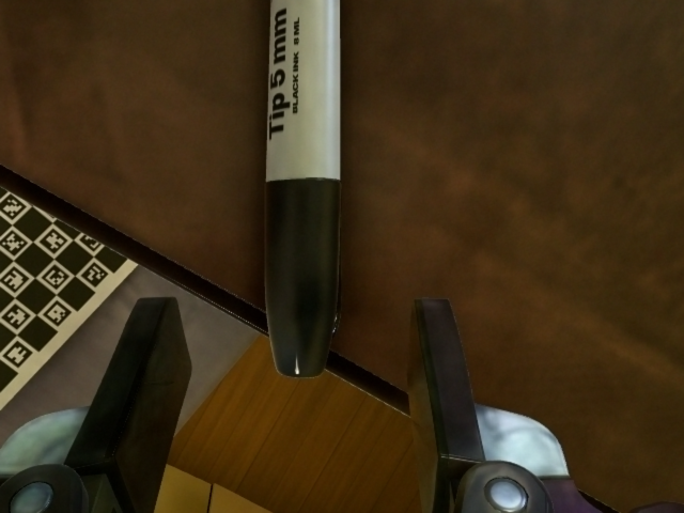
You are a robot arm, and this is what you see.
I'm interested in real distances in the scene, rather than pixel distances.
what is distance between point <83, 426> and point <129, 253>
9 centimetres

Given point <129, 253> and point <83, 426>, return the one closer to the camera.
point <83, 426>

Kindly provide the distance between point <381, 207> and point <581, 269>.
6 centimetres

